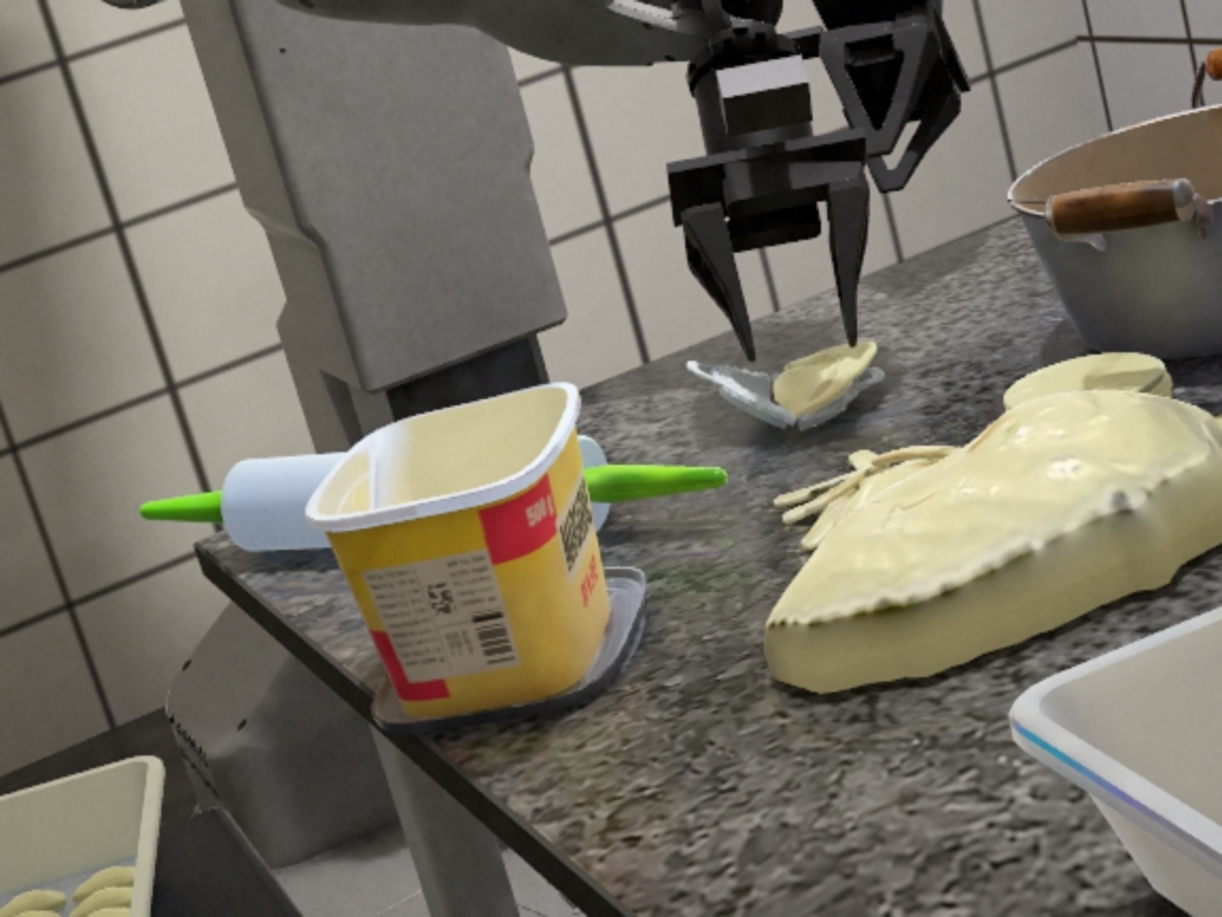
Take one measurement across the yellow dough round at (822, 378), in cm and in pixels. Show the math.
True size ~ 5.1 cm
Edge pixels: (774, 396), (869, 362)
Size in the image = sqrt((869 - 774)**2 + (396 - 362)**2) = 101 px
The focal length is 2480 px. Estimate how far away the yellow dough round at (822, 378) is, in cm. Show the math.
Distance from the camera = focal length * true size / size in the image = 2480 * 5.1 / 101 = 125.2 cm
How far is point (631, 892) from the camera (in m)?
0.84
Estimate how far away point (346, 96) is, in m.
1.71
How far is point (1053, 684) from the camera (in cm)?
74.7
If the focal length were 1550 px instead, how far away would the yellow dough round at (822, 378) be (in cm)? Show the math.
Distance from the camera = focal length * true size / size in the image = 1550 * 5.1 / 101 = 78.3 cm
